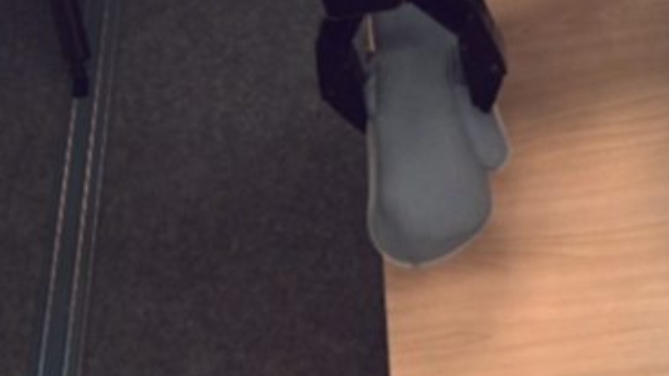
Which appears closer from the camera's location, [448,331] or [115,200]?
[448,331]

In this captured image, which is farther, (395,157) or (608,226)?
(608,226)

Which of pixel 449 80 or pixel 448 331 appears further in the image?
pixel 448 331

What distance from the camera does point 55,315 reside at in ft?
5.714

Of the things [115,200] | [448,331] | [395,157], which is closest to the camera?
[395,157]

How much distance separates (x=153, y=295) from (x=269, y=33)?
506mm

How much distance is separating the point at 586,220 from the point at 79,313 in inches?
40.56

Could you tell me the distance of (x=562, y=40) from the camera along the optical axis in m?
0.994

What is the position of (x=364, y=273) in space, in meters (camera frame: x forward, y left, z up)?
(1.657, -0.044, -0.123)

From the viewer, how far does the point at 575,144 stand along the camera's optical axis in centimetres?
93.6

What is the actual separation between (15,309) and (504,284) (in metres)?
1.107

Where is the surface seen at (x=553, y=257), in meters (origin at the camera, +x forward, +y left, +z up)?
(0.888, -0.171, -0.054)

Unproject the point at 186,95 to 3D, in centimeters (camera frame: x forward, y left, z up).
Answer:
(193.1, 25.0, 15.7)

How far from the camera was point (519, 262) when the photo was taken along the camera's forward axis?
894 millimetres

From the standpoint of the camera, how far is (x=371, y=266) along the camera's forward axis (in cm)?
166.0

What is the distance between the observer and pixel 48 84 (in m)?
2.032

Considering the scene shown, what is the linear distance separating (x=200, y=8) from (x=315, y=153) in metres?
0.413

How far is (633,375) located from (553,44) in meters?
0.313

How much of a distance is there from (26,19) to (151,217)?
56.4cm

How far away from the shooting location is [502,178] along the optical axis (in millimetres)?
938

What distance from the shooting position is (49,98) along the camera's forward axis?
2012 millimetres

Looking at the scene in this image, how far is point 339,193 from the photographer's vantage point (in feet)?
5.716

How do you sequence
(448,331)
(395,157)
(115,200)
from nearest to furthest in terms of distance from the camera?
(395,157) < (448,331) < (115,200)
